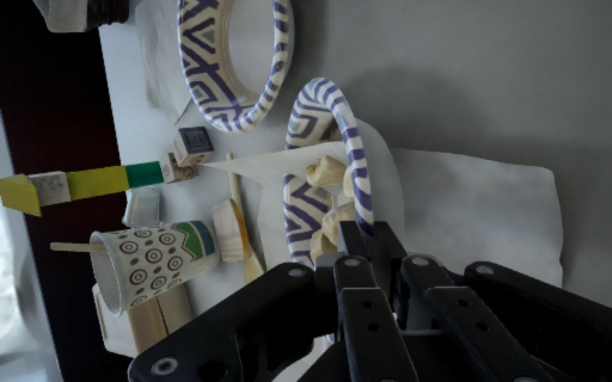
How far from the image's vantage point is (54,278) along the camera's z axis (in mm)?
1063

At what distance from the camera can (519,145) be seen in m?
0.19

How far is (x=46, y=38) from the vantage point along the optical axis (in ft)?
3.17

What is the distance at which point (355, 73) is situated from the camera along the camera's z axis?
25.6cm

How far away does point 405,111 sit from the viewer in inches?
9.23

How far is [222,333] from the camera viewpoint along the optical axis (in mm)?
90

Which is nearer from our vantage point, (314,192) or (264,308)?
(264,308)

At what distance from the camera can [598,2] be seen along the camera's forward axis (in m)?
0.16

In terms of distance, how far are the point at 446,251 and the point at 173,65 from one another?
13.98 inches

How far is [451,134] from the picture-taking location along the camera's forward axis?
21.6 cm

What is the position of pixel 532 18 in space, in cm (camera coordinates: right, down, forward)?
(10.4, -7.9, 17.7)

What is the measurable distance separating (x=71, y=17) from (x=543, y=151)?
0.50 metres

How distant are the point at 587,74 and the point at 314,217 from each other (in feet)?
0.60

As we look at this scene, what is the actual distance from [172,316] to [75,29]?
1.227ft

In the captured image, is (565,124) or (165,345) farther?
(565,124)

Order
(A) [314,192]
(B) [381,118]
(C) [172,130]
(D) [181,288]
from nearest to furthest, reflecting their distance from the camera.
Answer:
1. (B) [381,118]
2. (A) [314,192]
3. (C) [172,130]
4. (D) [181,288]

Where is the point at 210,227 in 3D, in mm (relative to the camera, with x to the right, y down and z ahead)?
(-109, 42, 443)
